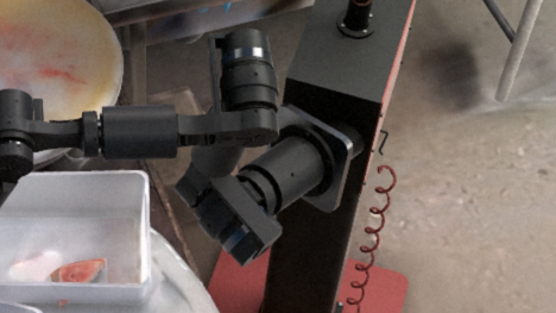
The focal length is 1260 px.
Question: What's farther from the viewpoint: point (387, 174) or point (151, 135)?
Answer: point (387, 174)

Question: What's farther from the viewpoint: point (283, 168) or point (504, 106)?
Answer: point (504, 106)

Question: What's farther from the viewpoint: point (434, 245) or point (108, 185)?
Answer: point (434, 245)

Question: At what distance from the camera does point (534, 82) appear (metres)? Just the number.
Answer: 3.61

